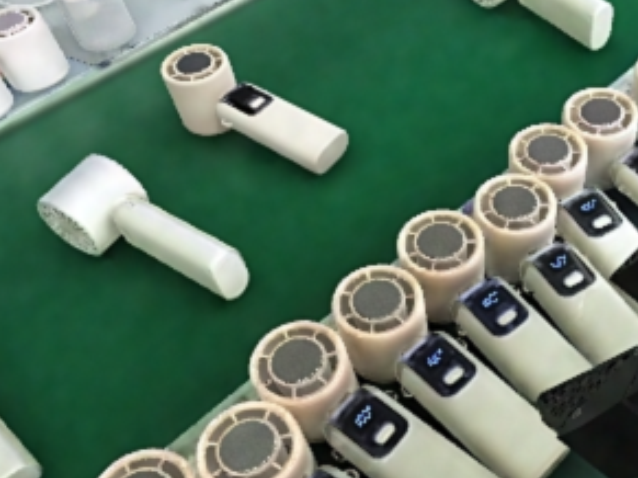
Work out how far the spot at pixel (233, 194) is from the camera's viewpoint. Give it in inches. 24 in
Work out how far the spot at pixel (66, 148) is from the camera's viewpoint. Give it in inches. 28 in
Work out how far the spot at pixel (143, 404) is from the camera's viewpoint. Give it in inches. 19 in
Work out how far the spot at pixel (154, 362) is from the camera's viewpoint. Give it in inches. 20 in
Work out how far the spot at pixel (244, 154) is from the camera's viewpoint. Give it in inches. 25 in
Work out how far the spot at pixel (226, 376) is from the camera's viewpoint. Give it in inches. 19 in
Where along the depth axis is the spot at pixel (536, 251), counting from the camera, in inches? 18 in
